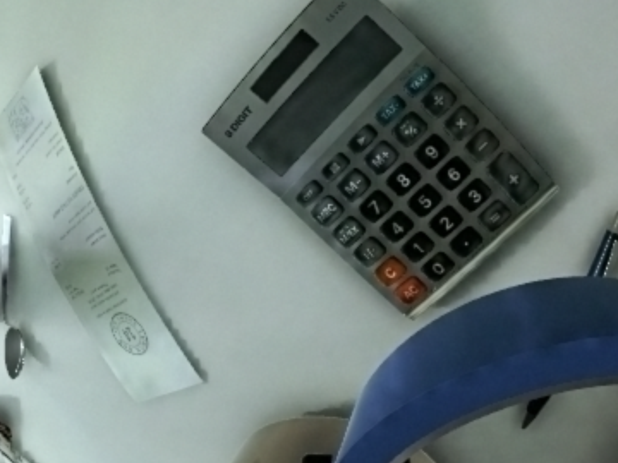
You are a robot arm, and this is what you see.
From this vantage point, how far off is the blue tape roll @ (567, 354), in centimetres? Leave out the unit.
5.3
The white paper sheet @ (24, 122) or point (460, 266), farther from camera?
white paper sheet @ (24, 122)
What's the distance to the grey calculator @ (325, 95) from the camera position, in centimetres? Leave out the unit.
18.1
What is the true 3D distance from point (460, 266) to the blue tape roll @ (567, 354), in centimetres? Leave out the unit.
14.7
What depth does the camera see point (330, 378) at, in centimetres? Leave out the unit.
24.8
